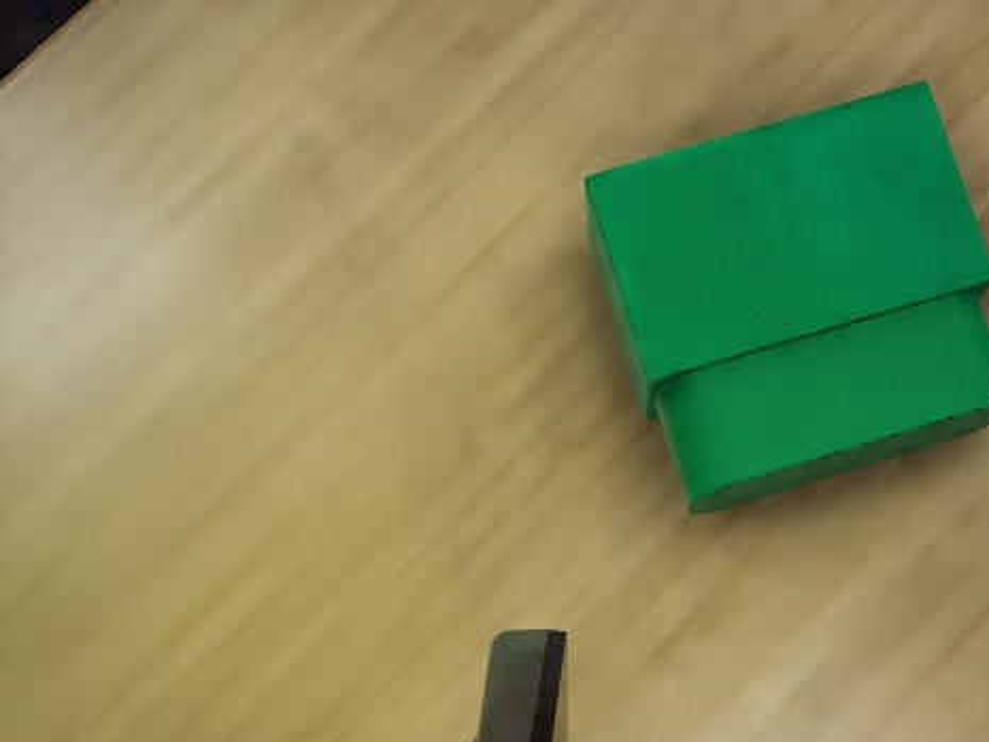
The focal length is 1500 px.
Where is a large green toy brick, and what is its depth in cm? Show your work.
Location: (768, 241)
Opposite edges: (625, 351), (984, 242)
Size in pixels = √((984 - 625)² + (351 - 242)²) = 375 px
True size ≈ 6.4 cm
Depth = focal length × true size / size in pixels = 1500 × 6.4 / 375 = 25.6 cm
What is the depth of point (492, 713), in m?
0.139
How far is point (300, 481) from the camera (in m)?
0.279
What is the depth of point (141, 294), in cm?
28.3
